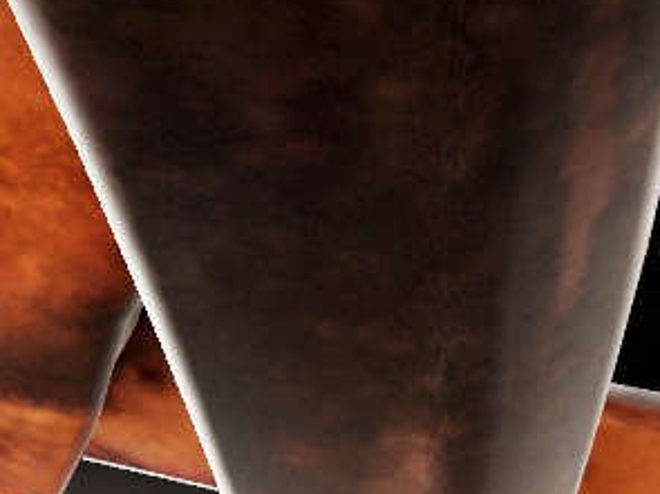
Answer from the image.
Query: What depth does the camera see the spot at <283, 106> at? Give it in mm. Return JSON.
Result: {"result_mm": 121}
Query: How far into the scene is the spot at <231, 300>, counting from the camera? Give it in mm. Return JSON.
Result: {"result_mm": 152}
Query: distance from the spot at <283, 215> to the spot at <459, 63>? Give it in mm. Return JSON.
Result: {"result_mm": 34}
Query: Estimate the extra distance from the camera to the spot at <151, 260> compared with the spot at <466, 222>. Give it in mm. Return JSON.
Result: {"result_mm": 20}
